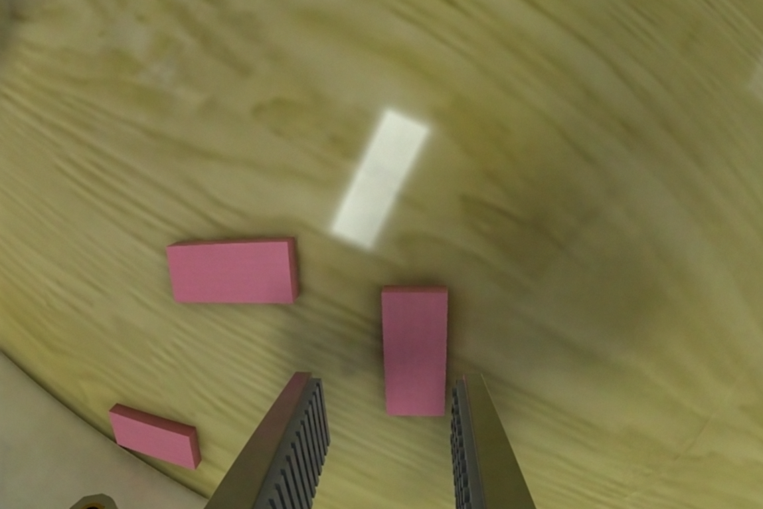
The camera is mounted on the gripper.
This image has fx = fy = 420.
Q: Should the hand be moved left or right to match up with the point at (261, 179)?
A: left
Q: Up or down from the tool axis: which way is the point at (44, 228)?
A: up
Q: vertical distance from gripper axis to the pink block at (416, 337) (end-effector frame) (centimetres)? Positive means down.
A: -1.1
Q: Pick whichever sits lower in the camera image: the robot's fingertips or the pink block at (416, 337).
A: the robot's fingertips
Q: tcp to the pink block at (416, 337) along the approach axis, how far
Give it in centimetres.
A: 2.6
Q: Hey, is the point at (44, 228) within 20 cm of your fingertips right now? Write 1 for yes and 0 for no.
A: 1
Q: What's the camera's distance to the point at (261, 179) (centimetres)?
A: 12.1
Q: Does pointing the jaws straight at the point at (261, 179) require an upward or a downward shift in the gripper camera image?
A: up
